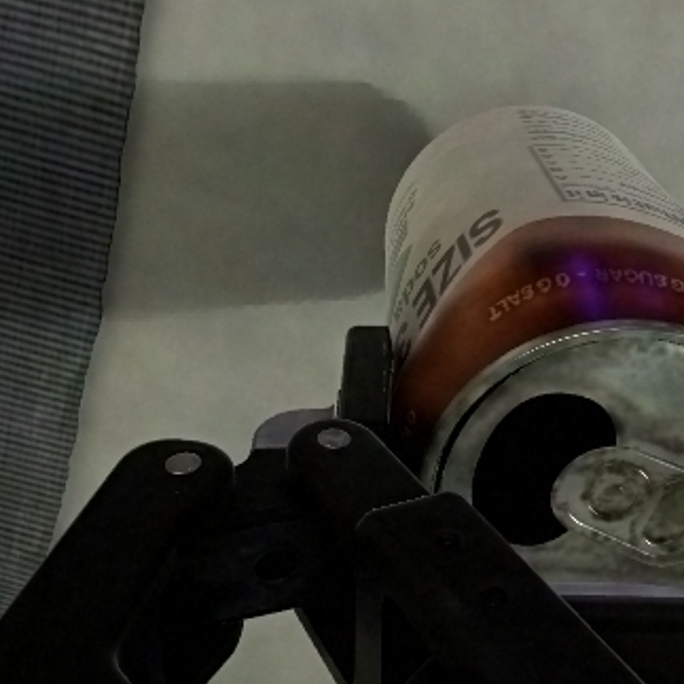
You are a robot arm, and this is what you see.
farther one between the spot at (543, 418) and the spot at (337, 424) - the spot at (543, 418)
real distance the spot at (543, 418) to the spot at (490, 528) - 0.123m
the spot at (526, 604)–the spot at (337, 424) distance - 0.044m
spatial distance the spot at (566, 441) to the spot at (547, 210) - 0.075m
